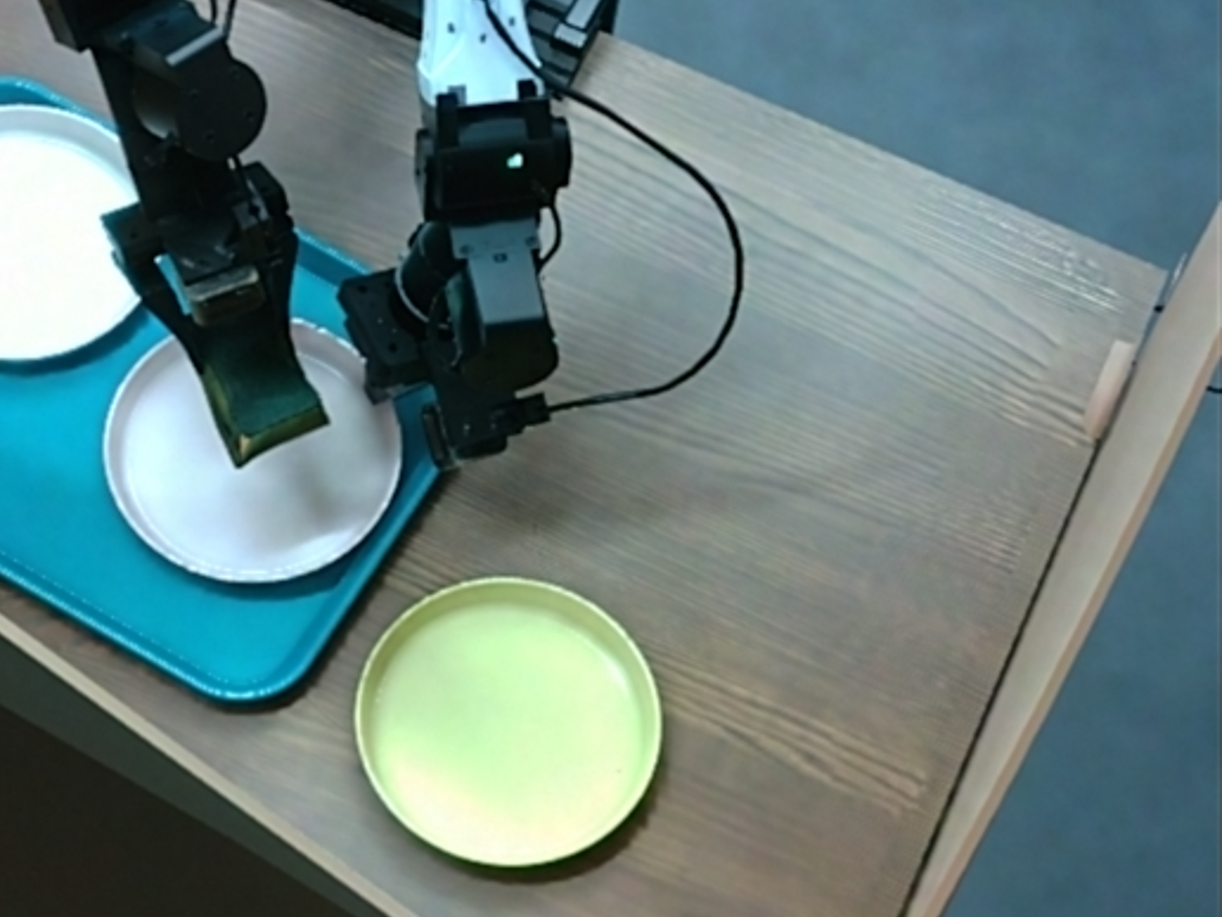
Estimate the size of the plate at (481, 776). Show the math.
Physical span ≈ 18.1 cm
Edges: (402, 616), (613, 826)
Span in the image = √((613 - 402)² + (826 - 616)²) = 298 px
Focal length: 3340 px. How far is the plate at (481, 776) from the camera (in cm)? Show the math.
Distance from the camera = focal length × physical span / span in the image = 3340 × 18.1 / 298 = 202.9 cm
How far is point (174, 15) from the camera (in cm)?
184.7
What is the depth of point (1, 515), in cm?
206.2
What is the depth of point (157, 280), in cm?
192.8
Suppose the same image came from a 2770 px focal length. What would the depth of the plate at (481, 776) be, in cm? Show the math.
Distance from the camera = focal length × physical span / span in the image = 2770 × 18.1 / 298 = 168.2 cm
